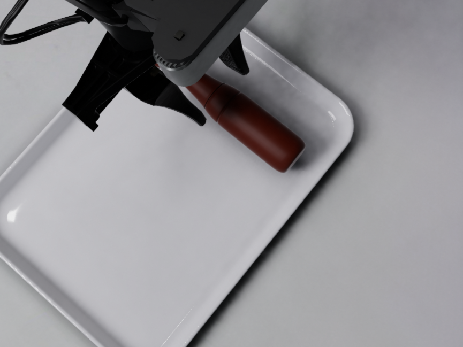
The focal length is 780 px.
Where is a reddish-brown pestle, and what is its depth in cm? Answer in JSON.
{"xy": [242, 110], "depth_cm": 58.4}
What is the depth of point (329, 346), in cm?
56.7
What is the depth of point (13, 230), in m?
0.60
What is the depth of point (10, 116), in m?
0.63
